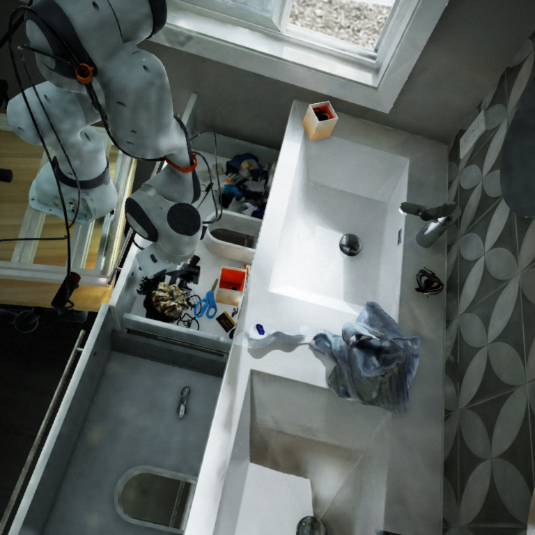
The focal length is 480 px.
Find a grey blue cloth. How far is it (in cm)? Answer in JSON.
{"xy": [365, 360], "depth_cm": 100.8}
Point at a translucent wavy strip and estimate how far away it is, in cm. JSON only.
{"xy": [258, 332], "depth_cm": 108.4}
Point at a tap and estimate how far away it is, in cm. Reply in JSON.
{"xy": [433, 226], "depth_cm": 121.7}
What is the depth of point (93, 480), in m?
1.131
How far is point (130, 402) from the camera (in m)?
1.226
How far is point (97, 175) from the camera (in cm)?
116.9
